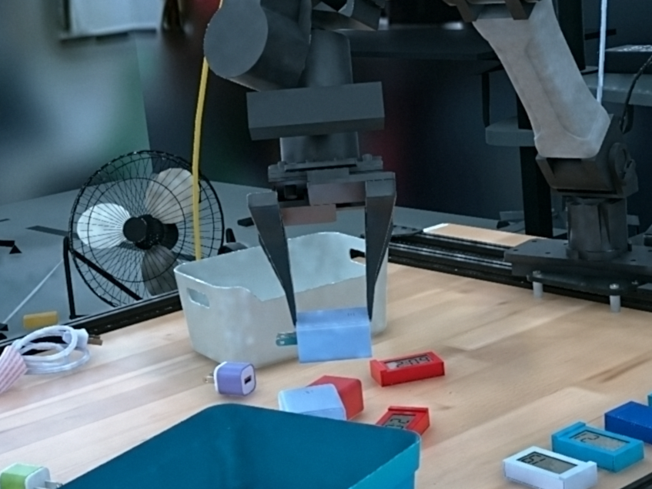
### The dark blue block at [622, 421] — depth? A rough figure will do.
1.02 meters

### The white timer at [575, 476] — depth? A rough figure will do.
0.93 meters

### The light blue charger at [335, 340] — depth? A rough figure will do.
0.97 meters

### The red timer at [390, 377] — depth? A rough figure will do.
1.19 meters

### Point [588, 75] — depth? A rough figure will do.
2.00 meters

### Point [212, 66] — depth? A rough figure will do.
0.93 meters

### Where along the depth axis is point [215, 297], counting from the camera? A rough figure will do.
1.26 meters

